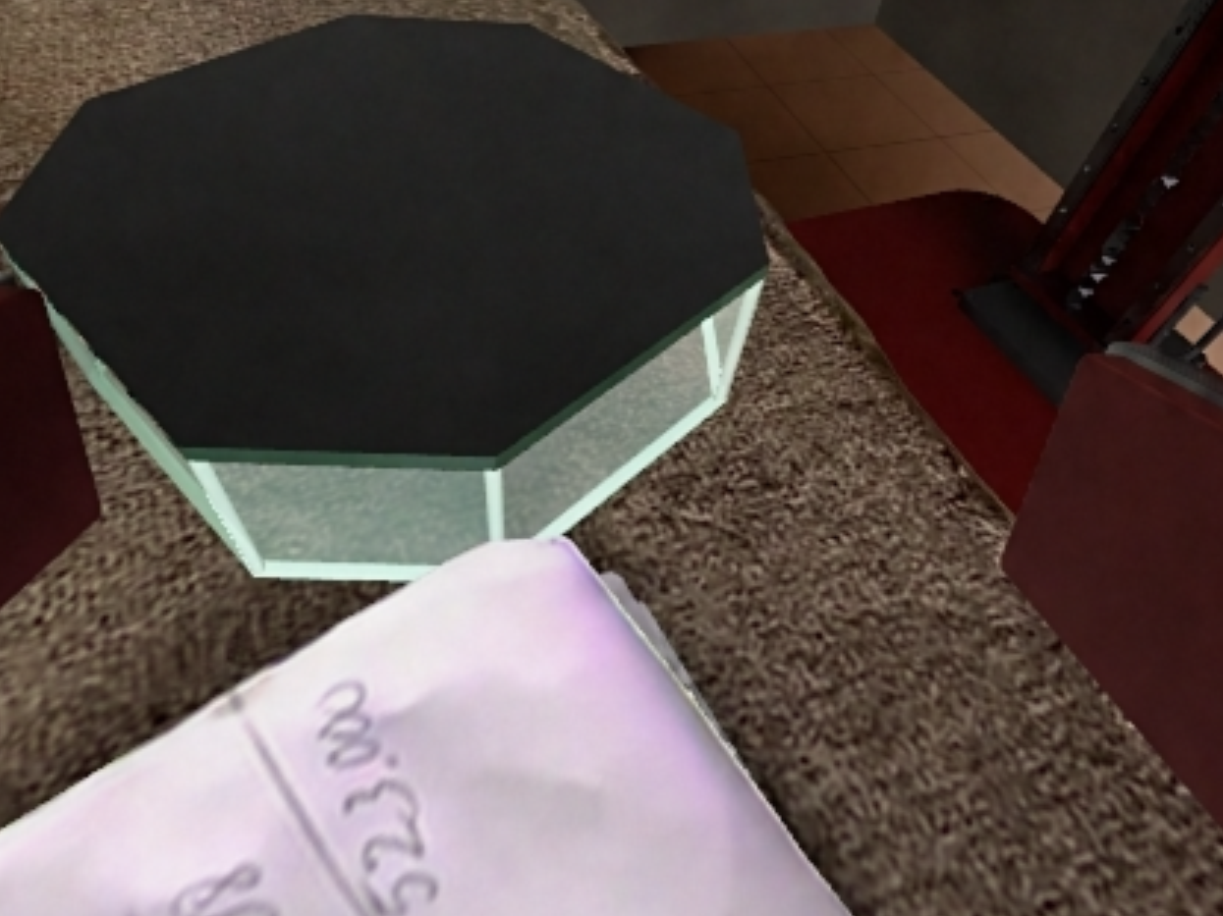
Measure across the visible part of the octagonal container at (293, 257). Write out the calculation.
Actual size ≈ 13.2 cm
Opposite edges: (97, 390), (748, 179)
Size in pixels = √((748 - 97)² + (390 - 179)²) = 684 px
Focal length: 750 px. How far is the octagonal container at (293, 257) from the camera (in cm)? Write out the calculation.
Depth = focal length · actual size / size in pixels = 750 · 13.2 / 684 = 14.5 cm
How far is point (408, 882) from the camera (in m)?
0.11
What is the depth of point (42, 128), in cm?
23.3
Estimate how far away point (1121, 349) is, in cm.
6.7
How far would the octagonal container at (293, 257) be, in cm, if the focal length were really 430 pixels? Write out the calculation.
Depth = focal length · actual size / size in pixels = 430 · 13.2 / 684 = 8.3 cm
